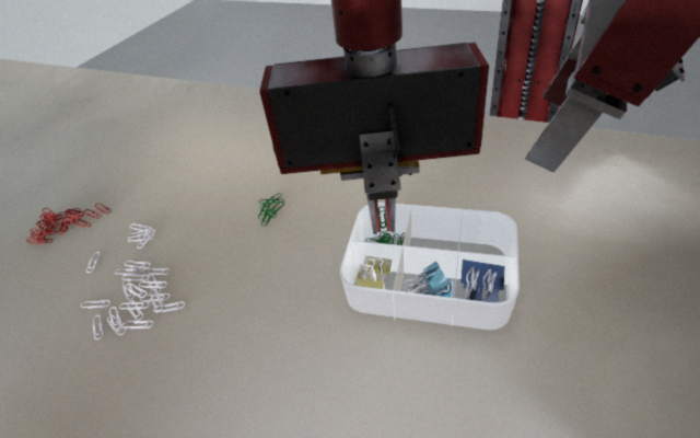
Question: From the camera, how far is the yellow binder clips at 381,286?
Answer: 42.3 centimetres.

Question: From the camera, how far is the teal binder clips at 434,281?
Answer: 40.7 centimetres.

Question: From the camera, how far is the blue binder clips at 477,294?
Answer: 40.5 centimetres.

